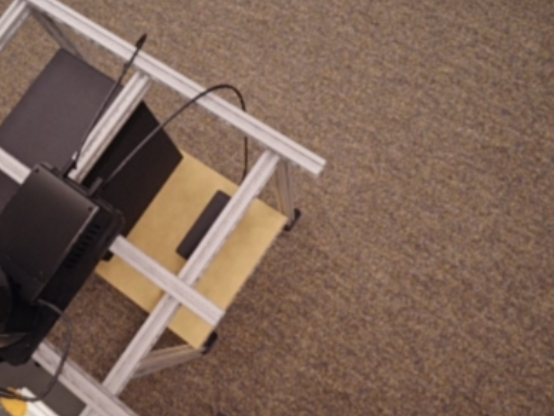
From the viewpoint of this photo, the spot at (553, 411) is 0.970 meters away.
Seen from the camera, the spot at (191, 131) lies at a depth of 1.129 meters.
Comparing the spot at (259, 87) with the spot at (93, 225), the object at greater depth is the spot at (259, 87).
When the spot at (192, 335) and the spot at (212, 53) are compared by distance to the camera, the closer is the spot at (192, 335).
